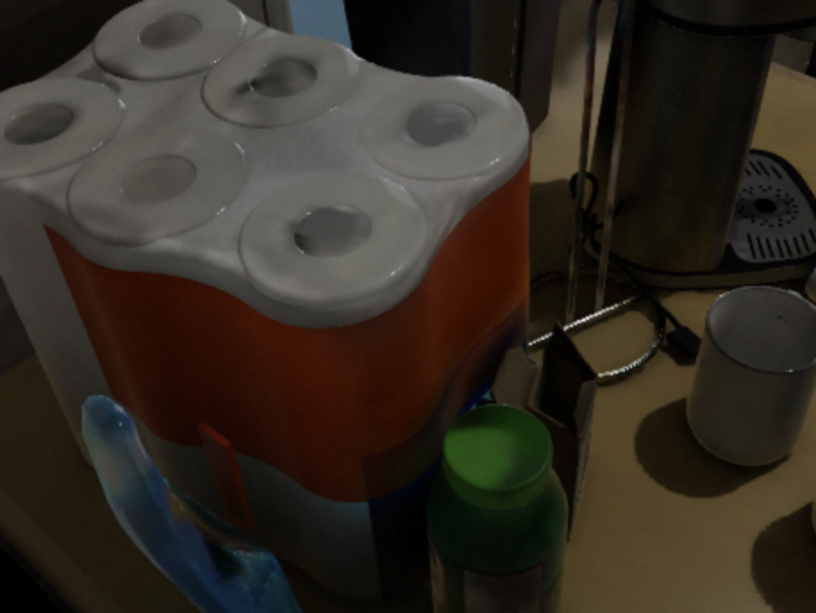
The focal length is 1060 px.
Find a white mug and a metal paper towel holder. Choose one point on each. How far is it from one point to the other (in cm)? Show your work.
White mug: pixel (774, 376), depth ≈ 71.7 cm
Metal paper towel holder: pixel (620, 111), depth ≈ 75.4 cm
Offset across the image ≈ 21.0 cm
Depth offset = 75.4 − 71.7 = 3.7 cm
Distance = √(offset across the image² + depth offset²) = √(21.0² + 3.7²) = 21.3 cm
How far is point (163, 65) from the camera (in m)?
0.667
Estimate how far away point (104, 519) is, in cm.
79.1
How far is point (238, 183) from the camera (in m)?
0.585
